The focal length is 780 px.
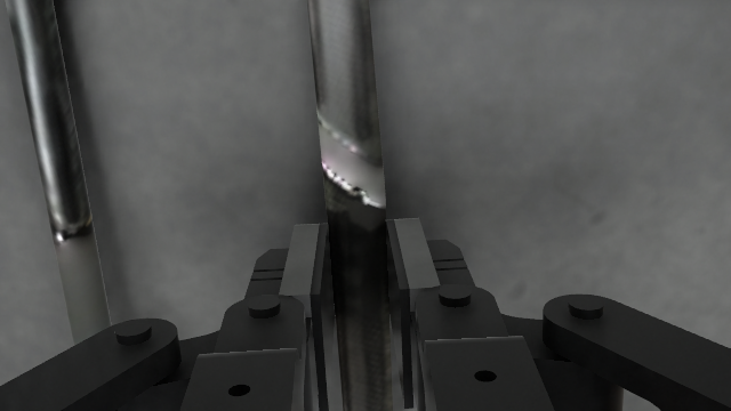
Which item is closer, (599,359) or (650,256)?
(599,359)

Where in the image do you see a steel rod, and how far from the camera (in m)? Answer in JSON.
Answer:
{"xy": [43, 61], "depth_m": 0.142}

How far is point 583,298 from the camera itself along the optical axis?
11.2 centimetres

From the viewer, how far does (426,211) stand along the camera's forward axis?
0.555 feet

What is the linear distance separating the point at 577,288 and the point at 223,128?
8.7 cm

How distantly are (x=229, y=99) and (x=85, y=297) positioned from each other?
4.9 centimetres

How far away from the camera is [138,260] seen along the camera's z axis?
0.173 meters

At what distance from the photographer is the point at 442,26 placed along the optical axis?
152 mm

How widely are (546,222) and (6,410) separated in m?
0.115

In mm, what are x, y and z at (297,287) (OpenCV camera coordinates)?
(-11, 13, 127)

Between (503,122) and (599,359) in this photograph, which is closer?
(599,359)

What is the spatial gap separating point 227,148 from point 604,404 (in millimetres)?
90

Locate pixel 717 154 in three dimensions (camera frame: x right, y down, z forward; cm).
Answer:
(7.4, -1.1, 16.5)

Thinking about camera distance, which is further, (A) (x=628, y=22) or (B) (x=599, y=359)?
(A) (x=628, y=22)

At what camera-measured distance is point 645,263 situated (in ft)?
0.577

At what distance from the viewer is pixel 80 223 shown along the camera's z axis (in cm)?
15.2

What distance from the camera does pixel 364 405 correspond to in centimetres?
17.0

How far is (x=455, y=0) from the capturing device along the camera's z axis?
0.150 meters
